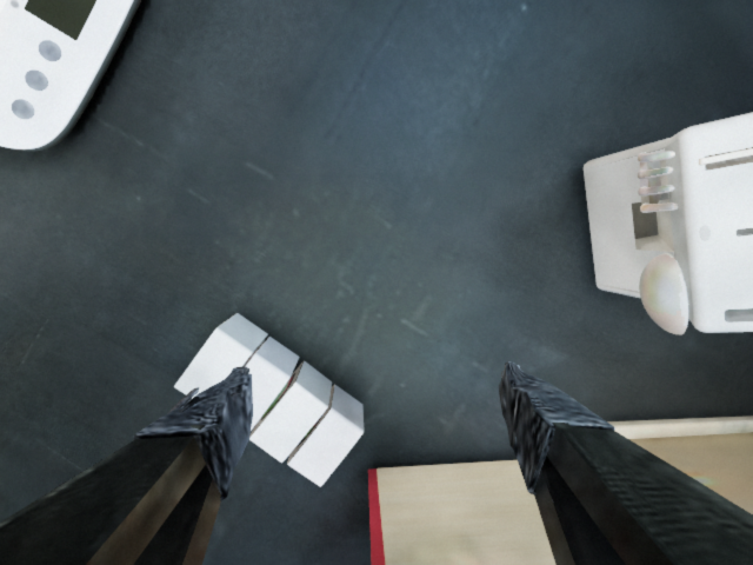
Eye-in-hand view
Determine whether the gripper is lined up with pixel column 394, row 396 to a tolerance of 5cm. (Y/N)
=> N.
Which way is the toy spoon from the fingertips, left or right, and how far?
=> Right: 10.1cm.
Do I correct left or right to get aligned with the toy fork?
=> Right.
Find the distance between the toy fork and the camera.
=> About 14.8cm.
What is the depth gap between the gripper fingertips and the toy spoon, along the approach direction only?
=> About 4.3cm.
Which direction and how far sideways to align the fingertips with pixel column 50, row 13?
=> Left: 14.6cm.
